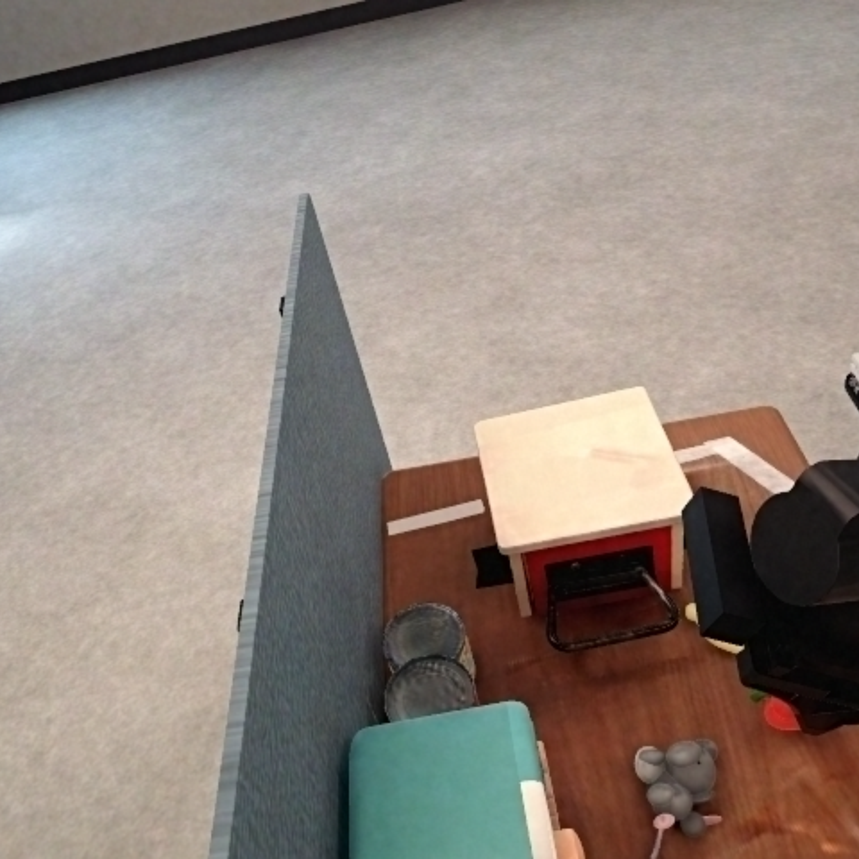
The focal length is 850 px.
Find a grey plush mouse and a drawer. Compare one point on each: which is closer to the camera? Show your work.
Grey plush mouse: pixel (693, 768), depth ≈ 56.0 cm
Drawer: pixel (611, 573), depth ≈ 67.1 cm
Compare the depths: 56.0 < 67.1
Closer: grey plush mouse
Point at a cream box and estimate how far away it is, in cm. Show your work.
Position in the image: (639, 484)
Edge pixels: (492, 518), (687, 482)
Size in pixels = sqrt((687 - 492)^2 + (518 - 482)^2) = 198 px
True size ≈ 15.2 cm
Distance from the camera = focal length * true size / size in pixels = 850 * 15.2 / 198 = 65.3 cm
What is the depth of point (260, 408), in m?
2.109
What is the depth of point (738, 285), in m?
2.106
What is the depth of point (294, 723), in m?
0.431
